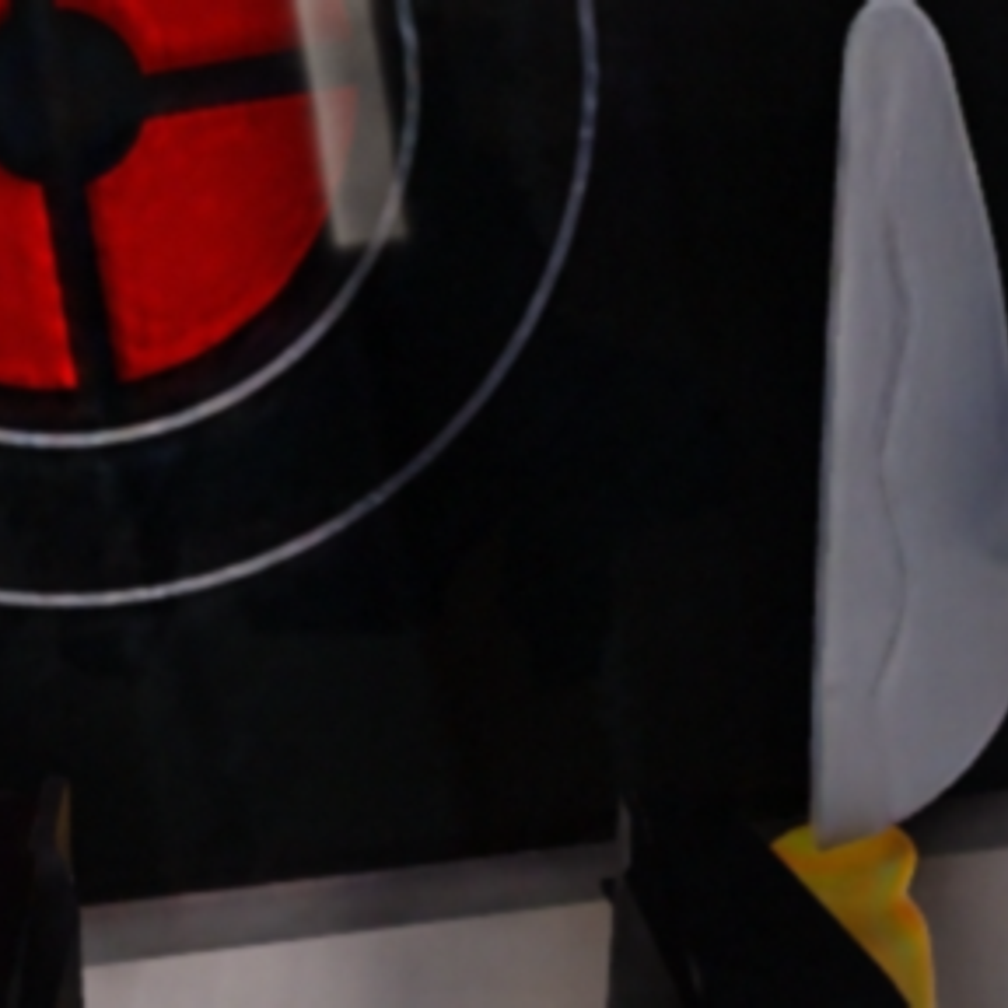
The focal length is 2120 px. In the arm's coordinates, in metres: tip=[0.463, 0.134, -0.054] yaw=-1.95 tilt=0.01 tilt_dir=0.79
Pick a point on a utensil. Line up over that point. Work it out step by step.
Utensil: pixel (901, 523)
Spot straight below the gripper: (342, 725)
Error right in the picture ≈ 0.048 m
Error up in the picture ≈ 0.023 m
Picture right, in the arm's axes = (cos(yaw), sin(yaw)) = (cos(-1.95), sin(-1.95)) = (-0.370, -0.929)
Picture up, in the arm's axes = (-sin(yaw), cos(yaw)) = (0.929, -0.370)
Move = error right · picture right + error up · picture up = 0.048 · (-0.370, -0.929) + 0.023 · (0.929, -0.370) = (0.004, -0.053) m
Target = tip + move = (0.463, 0.134) + (0.004, -0.053) = (0.467, 0.081) m
Distance to move = √(0.004² + (-0.053)²) = 0.053 m
Lined up before moving (within 0.02 m)? 0.053 ≥ 0.02, so no
